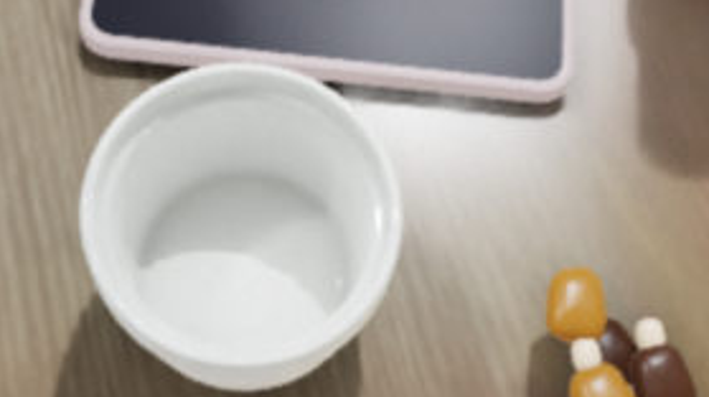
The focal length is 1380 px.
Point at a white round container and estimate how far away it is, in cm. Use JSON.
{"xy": [306, 232], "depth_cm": 42.1}
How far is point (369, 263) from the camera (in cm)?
36.8
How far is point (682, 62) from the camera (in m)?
0.464
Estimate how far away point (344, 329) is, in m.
0.351
